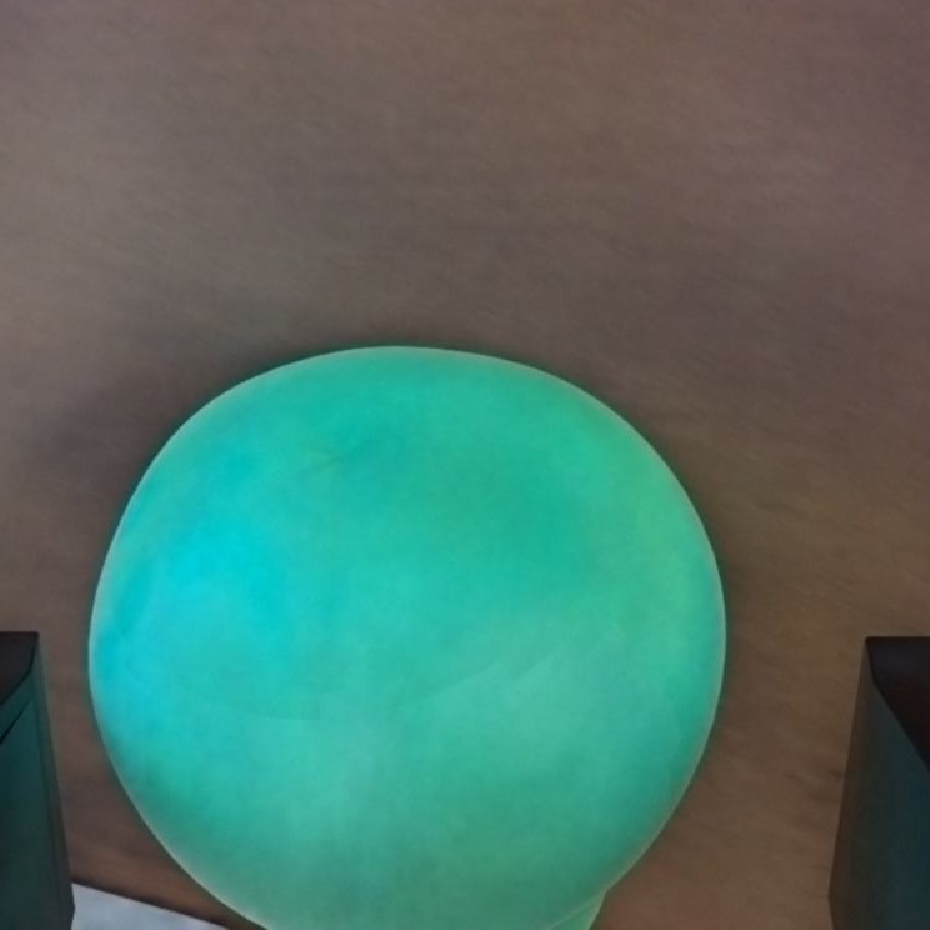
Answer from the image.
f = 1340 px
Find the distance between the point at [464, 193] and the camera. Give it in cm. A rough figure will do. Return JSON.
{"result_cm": 10}
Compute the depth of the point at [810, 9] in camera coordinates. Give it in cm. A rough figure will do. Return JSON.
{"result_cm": 10}
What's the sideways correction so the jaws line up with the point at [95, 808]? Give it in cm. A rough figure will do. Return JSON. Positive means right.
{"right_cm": -3}
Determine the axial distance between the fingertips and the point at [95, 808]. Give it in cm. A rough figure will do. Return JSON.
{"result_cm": 2}
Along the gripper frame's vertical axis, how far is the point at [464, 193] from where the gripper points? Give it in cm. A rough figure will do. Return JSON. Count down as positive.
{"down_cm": -4}
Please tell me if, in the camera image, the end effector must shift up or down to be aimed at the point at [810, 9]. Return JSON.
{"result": "up"}
